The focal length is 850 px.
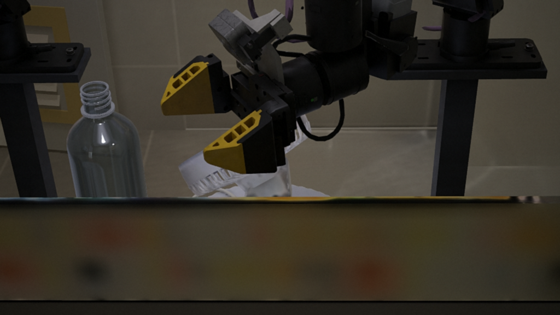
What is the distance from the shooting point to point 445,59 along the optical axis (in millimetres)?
1122

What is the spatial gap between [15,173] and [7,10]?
0.895 feet

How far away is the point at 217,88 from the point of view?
2.889 ft

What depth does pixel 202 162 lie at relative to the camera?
4.078 ft

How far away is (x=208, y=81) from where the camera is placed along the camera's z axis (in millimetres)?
870

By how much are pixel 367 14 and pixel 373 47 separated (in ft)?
0.123

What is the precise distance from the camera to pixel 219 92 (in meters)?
0.884

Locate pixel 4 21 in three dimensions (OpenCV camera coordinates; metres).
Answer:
(-0.361, -0.178, 1.112)

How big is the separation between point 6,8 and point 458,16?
576 millimetres

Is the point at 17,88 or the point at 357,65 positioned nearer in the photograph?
the point at 357,65

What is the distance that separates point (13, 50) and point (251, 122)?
48.5 centimetres

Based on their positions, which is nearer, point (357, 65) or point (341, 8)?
point (341, 8)

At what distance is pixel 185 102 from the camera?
866mm

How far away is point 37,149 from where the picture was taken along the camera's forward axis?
4.018 feet

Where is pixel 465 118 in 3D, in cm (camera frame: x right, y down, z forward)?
(25.7, -5.4, 117.8)

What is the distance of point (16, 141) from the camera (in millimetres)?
1215
